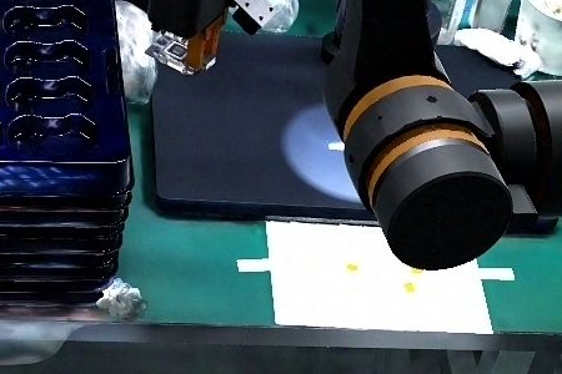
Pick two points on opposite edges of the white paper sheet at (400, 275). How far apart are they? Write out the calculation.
Real size: about 20.2 cm
Endpoints: (271, 270), (480, 279)
Apparent size = sqrt((480 - 271)^2 + (279 - 270)^2) = 209 px
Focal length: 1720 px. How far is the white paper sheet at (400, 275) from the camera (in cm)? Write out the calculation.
Distance = focal length * real size / apparent size = 1720 * 20.2 / 209 = 166.2 cm
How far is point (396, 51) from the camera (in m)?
1.155
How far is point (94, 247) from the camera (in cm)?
150.8
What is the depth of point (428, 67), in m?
1.169
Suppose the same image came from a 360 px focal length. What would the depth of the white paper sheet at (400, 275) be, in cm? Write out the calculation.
Distance = focal length * real size / apparent size = 360 * 20.2 / 209 = 34.8 cm
